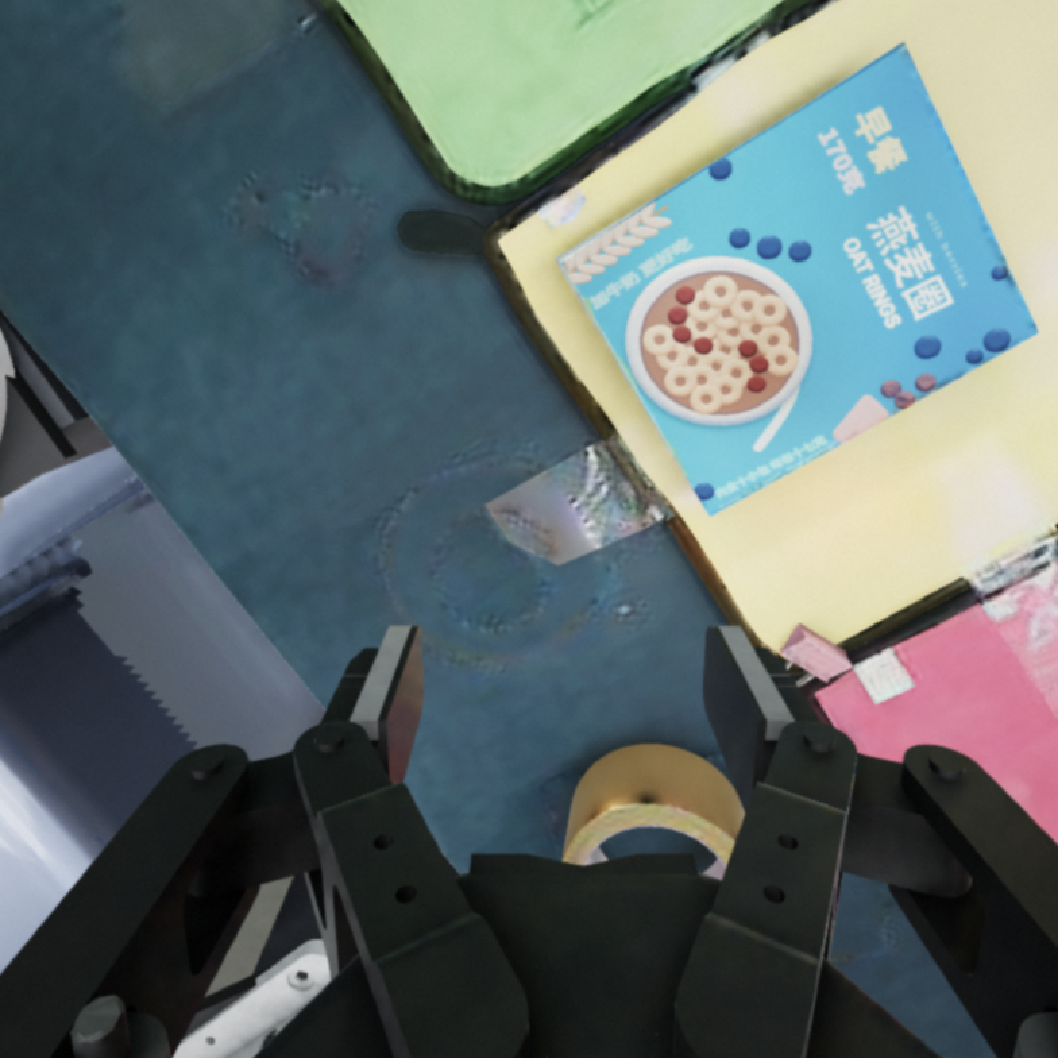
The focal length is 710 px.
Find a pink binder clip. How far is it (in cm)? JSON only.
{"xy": [827, 657], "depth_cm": 37.8}
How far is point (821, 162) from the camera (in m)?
0.298
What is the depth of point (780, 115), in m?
0.333
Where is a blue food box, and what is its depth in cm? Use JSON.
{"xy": [817, 254], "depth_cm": 30.6}
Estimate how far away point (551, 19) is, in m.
0.327
